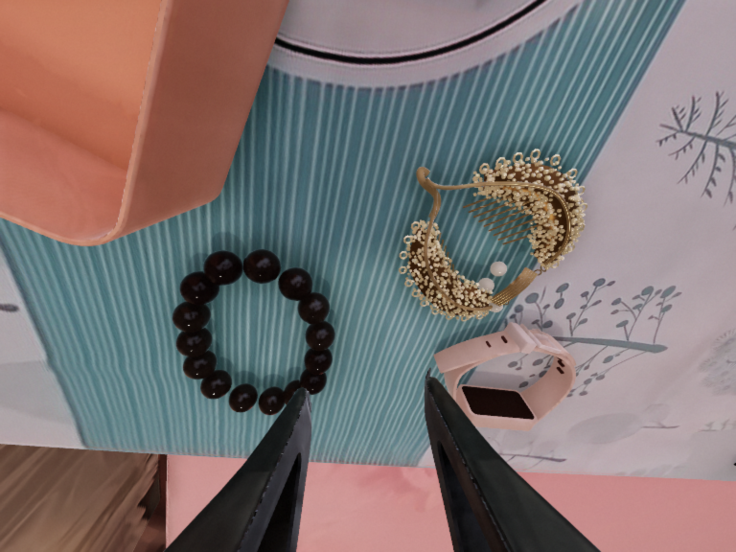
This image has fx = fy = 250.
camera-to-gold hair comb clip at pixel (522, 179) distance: 9.7 centimetres.
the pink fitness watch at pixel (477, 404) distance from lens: 15.1 centimetres.
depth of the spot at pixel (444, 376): 15.9 centimetres.
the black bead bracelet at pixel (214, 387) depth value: 13.7 centimetres.
